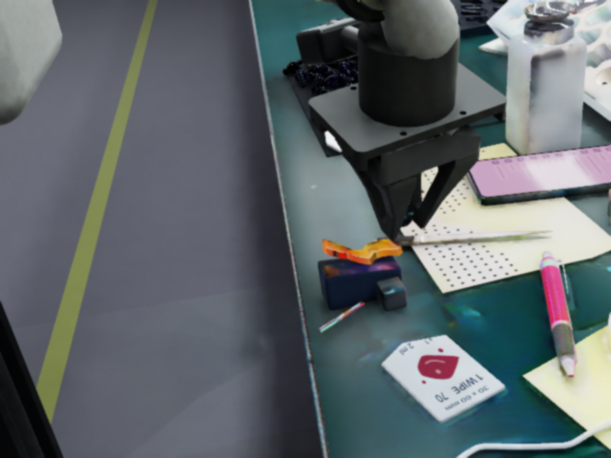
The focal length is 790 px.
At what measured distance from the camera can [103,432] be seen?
158.4 cm

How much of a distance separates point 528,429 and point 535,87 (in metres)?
0.35

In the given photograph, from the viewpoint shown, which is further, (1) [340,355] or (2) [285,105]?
(2) [285,105]

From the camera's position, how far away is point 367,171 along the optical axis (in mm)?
462

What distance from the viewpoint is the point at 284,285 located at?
6.385 ft

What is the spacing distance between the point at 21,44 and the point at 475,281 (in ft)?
1.17

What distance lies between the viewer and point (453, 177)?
48.6 centimetres

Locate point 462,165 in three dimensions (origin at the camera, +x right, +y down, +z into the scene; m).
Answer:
(0.094, -0.038, 0.476)

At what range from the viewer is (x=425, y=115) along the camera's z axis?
44.5 cm

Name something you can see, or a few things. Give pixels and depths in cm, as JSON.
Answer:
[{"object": "bottle", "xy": [535, 91], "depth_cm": 70.8}, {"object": "tweezers", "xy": [501, 237], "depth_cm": 62.4}, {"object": "dark blue block", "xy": [359, 281], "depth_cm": 57.4}, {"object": "smartphone", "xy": [577, 176], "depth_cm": 68.6}, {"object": "pink marker pen", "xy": [558, 308], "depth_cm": 52.7}, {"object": "white packet", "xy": [432, 361], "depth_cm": 51.6}]

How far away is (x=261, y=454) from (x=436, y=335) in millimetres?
1010

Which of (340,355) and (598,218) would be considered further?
(598,218)

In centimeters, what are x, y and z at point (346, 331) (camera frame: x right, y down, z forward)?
(2.9, 7.2, 56.1)

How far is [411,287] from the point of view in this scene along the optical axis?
1.954ft

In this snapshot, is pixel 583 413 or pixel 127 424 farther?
pixel 127 424

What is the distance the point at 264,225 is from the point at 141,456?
85.5cm

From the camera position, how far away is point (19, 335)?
1.92 meters

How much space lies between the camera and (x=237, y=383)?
1.66 metres
